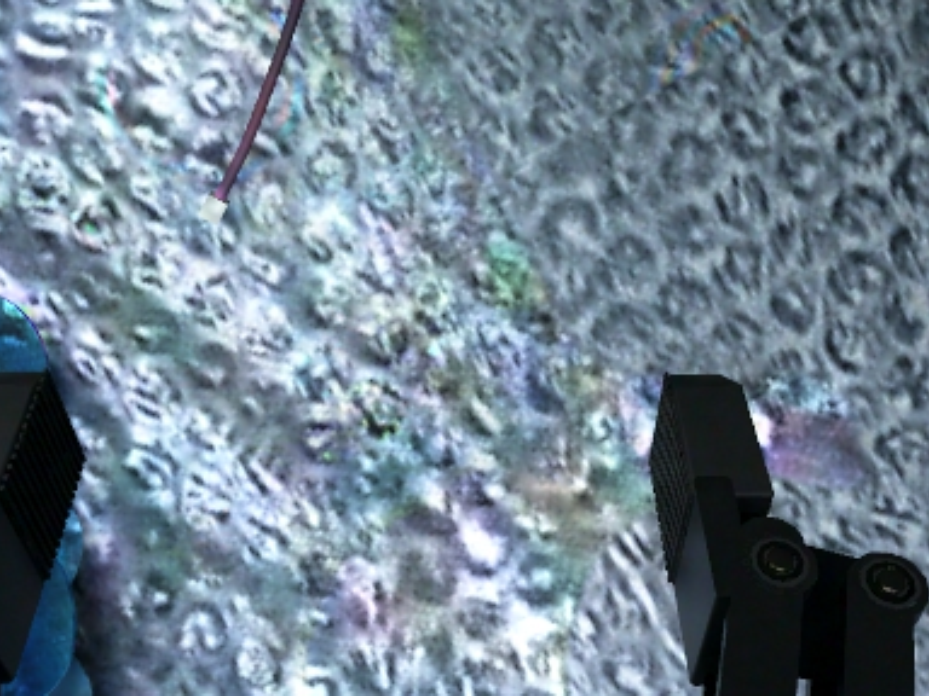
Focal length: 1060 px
The separation between the fingertips and the spot at column 584, row 368 measures 93 mm.
Along the gripper's pointing direction, the spot at column 378, row 636 lies ahead of the fingertips by 24 mm.
